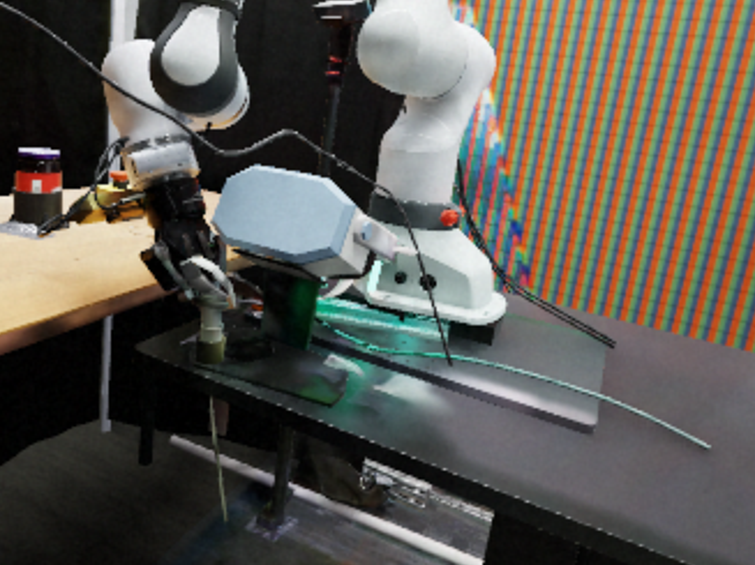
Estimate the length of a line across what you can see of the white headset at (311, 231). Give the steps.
Physical size ≈ 19.4 cm
Endpoints: (226, 181), (372, 267)
Size in the image = √((372 - 226)² + (267 - 181)²) = 169 px
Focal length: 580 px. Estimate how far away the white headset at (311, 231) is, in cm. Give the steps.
Depth = focal length × physical size / size in the image = 580 × 19.4 / 169 = 66.6 cm
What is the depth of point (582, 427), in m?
0.61
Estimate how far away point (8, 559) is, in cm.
136.9
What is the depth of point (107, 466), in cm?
173.2
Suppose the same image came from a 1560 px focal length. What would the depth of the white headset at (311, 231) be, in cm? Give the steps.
Depth = focal length × physical size / size in the image = 1560 × 19.4 / 169 = 179.1 cm
